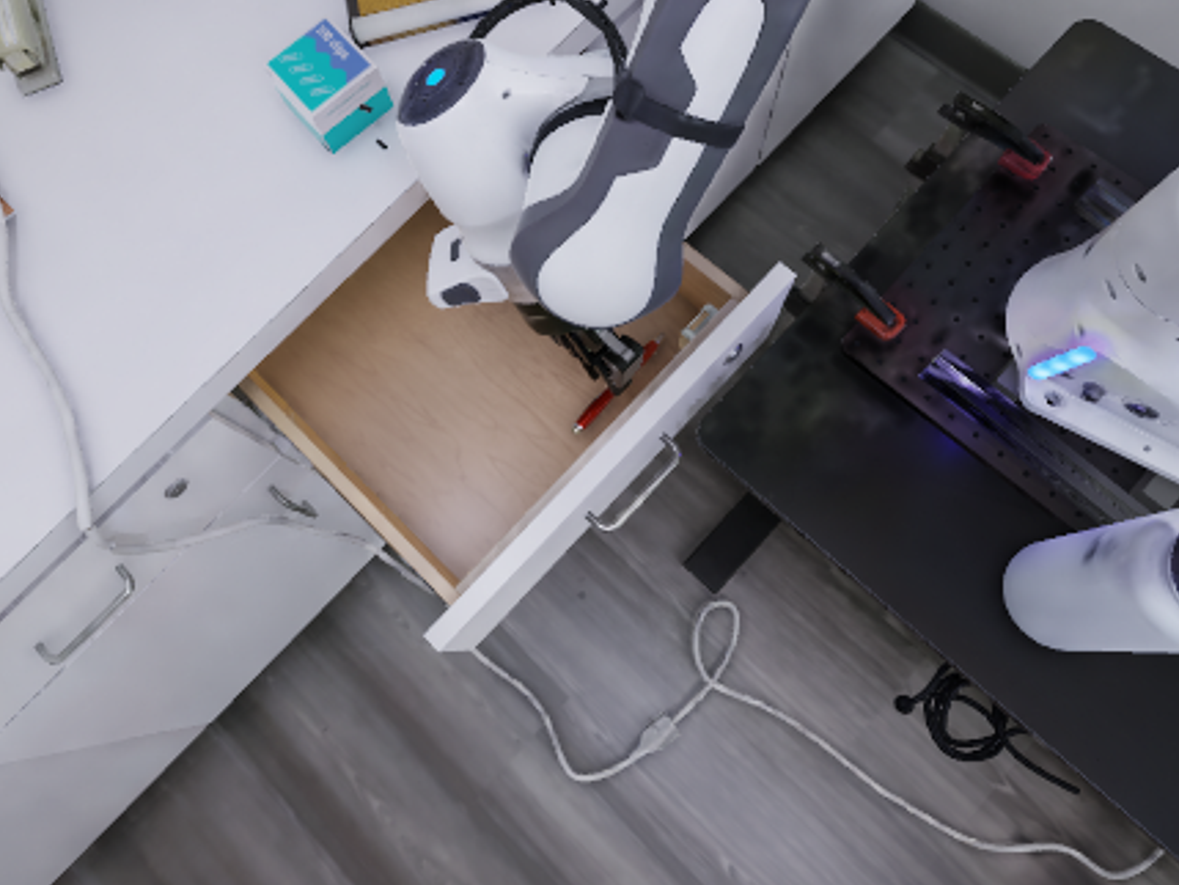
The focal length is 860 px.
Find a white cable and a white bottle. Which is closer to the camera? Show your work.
White cable: pixel (658, 735), depth ≈ 139.8 cm
White bottle: pixel (1051, 578), depth ≈ 64.0 cm
Comparison: 64.0 < 139.8
Closer to the camera: white bottle
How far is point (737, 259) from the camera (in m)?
1.628
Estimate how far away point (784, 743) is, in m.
1.398
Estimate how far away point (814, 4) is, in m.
1.200
